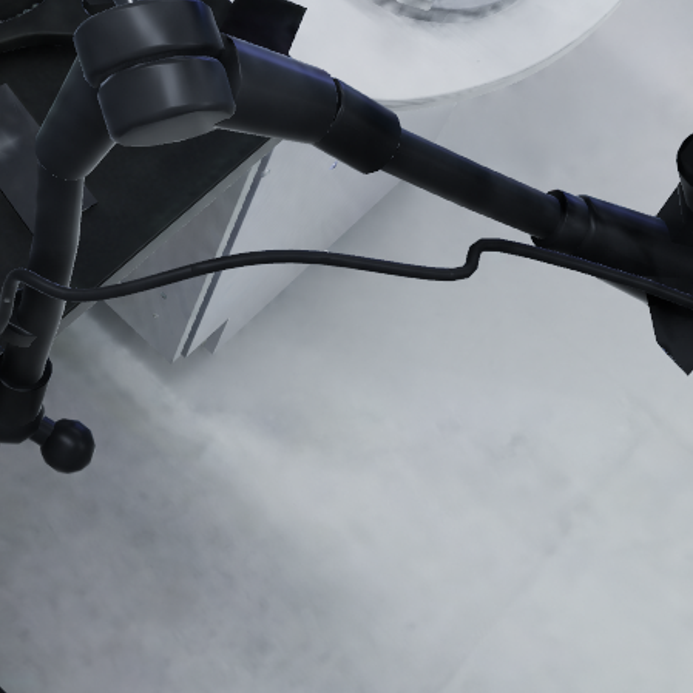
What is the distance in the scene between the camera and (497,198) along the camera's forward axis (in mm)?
601

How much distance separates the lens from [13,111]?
0.77 metres

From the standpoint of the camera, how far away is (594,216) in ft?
2.05

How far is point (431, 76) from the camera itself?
112.2 centimetres

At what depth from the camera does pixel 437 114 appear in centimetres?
153.7

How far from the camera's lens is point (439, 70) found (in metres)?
1.12

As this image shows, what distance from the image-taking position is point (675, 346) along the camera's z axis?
0.63 metres
